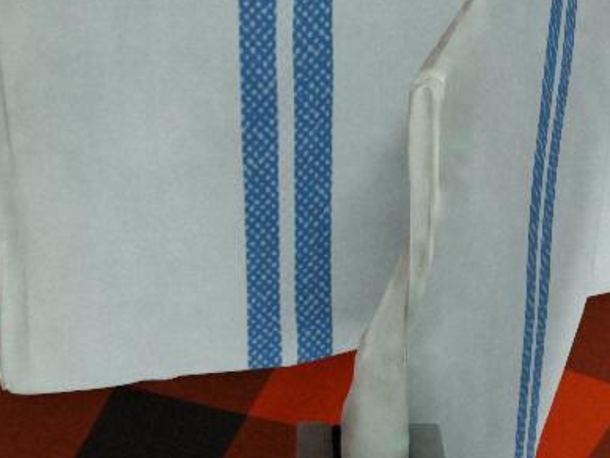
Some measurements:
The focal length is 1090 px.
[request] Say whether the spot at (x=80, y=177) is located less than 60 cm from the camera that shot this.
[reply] yes
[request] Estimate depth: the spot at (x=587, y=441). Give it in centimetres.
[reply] 35.5 cm
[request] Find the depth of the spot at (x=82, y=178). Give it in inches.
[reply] 10.4 in
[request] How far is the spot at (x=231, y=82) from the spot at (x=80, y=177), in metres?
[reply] 0.043 m
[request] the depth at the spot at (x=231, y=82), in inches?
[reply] 10.4 in
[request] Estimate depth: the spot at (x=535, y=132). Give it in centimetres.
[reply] 19.1 cm
